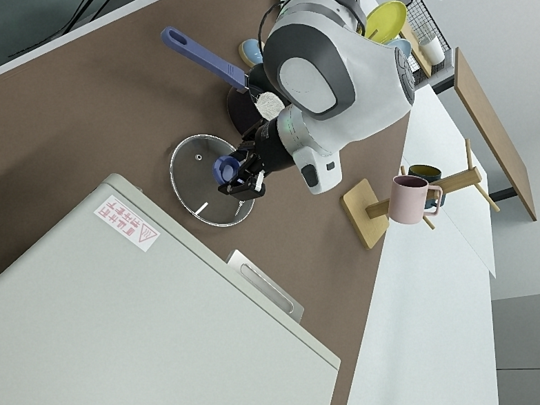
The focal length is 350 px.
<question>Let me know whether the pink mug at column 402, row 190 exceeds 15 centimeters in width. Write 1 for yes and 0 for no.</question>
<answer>0</answer>
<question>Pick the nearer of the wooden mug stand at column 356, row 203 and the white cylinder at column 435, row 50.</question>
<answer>wooden mug stand</answer>
